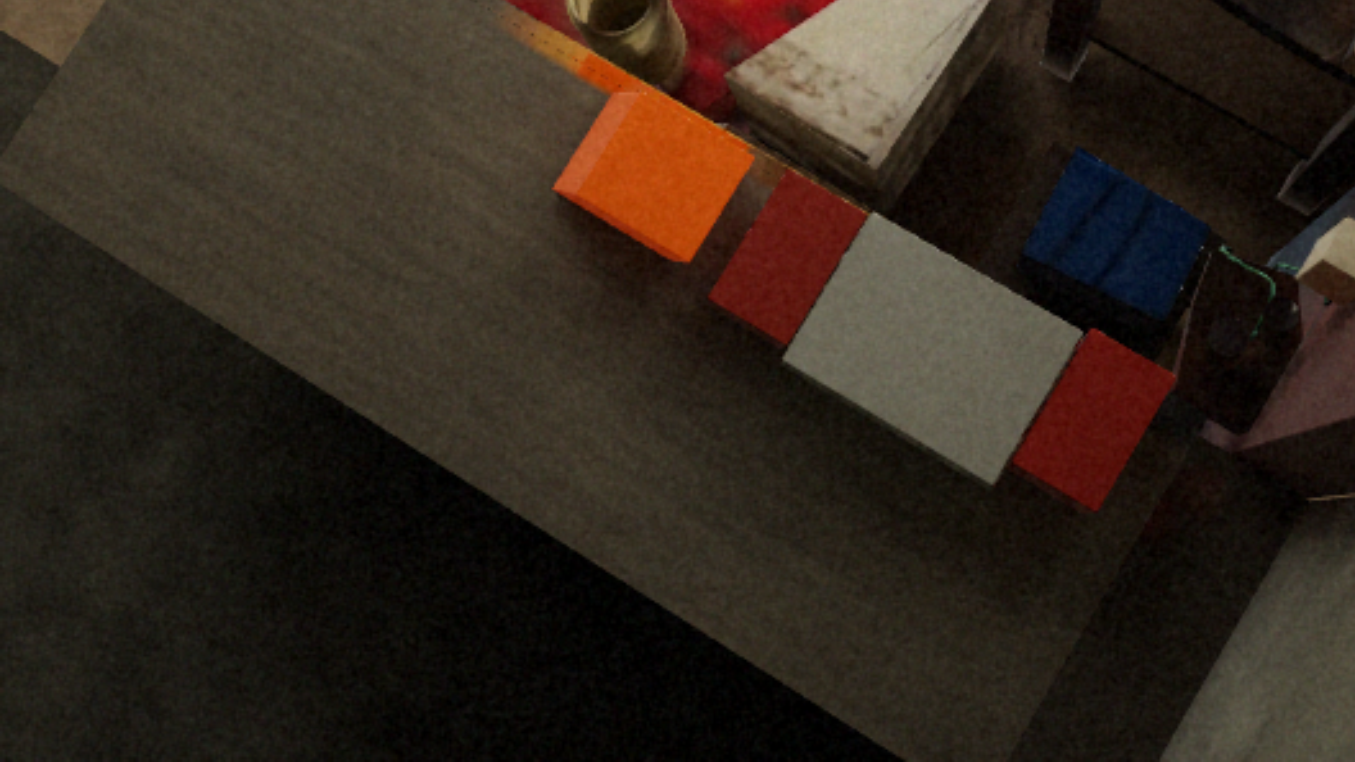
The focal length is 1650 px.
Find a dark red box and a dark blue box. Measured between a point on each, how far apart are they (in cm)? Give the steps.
Dark red box: pixel (750, 293), depth ~ 159.0 cm
Dark blue box: pixel (1109, 242), depth ~ 190.0 cm
Gap in the image plane ~ 40.5 cm
Depth gap = 190.0 - 159.0 = 31.0 cm
Distance = sqrt(gap in the image plane**2 + depth gap**2) = sqrt(40.5**2 + 31.0**2) = 51.0 cm
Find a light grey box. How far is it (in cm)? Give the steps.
Pixel: (950, 352)
Edges: (884, 428), (978, 272)
Apparent size = sqrt((978 - 884)**2 + (428 - 272)**2) = 182 px
Real size ~ 17.5 cm
Depth = focal length * real size / apparent size = 1650 * 17.5 / 182 = 158.7 cm
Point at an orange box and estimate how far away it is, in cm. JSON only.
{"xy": [653, 203], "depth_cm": 160.5}
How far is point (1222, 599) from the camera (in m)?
1.627
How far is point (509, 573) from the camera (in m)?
2.542
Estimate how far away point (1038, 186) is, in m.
2.042
